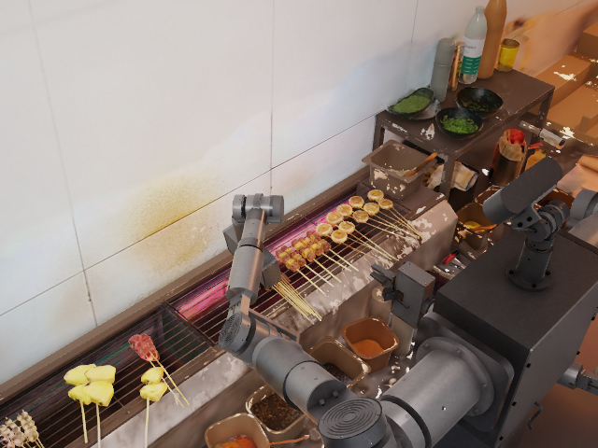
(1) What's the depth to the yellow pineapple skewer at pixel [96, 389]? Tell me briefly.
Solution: 1.52m.
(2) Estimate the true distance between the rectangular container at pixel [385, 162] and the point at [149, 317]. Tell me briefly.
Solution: Approximately 0.90m.
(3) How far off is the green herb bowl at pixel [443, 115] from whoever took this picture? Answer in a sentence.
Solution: It's 2.20m away.
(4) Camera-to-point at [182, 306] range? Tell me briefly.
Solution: Somewhere near 1.84m.
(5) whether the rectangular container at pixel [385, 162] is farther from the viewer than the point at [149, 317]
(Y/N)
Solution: Y
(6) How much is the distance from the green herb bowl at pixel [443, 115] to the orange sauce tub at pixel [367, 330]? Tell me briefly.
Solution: ~0.72m
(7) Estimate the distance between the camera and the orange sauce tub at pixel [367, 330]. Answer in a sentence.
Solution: It's 1.94m away.
